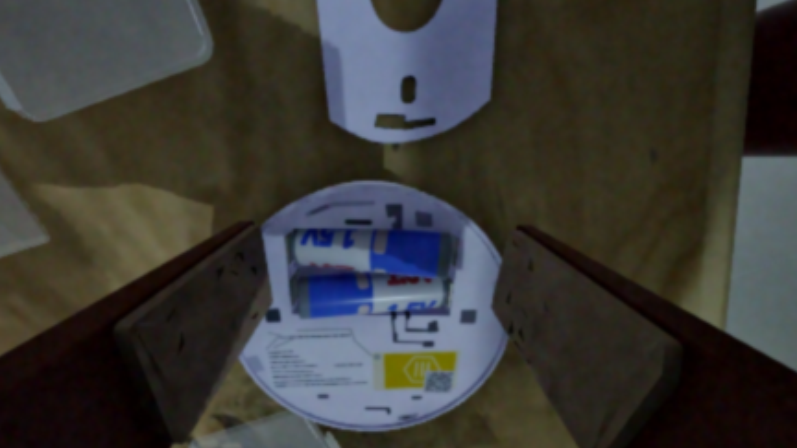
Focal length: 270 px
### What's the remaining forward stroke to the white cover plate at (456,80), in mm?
58 millimeters

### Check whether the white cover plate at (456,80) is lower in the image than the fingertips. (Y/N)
N

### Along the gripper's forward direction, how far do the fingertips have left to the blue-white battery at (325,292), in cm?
0.7 centimeters

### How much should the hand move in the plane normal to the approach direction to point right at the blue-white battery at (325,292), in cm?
1.6 centimeters left and 1.2 centimeters down

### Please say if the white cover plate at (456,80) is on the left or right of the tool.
right

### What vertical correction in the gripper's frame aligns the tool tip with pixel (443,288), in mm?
15 millimeters down

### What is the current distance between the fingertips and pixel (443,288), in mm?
31 millimeters

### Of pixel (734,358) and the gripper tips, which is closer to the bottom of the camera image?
pixel (734,358)

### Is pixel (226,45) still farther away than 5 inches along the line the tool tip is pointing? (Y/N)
N

